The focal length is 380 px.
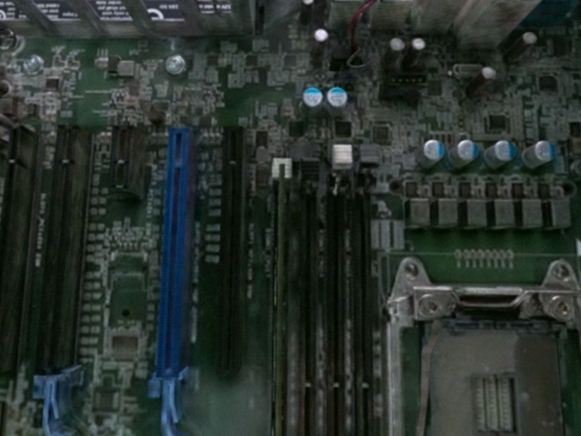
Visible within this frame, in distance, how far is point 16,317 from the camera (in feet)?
0.444

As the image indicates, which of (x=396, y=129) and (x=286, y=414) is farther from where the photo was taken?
(x=396, y=129)

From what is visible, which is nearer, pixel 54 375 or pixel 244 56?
pixel 54 375

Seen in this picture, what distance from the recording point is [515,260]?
143 millimetres

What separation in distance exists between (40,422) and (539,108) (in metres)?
0.223

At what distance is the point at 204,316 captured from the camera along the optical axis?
139 millimetres

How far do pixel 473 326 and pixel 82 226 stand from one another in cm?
14.9

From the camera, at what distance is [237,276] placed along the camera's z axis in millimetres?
131

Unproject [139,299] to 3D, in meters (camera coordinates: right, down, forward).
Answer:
(-0.057, 0.031, 0.139)

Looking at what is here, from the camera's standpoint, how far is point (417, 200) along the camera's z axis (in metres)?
0.139

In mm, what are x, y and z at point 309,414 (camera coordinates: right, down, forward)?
(7, 70, 132)

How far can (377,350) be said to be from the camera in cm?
13.8

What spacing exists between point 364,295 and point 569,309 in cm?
7.2

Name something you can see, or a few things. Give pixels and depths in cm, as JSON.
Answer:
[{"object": "ram stick", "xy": [281, 267], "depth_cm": 10.9}]

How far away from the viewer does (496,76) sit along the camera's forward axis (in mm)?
153

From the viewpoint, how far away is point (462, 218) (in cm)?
14.2

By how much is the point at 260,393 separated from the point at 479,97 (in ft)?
0.465
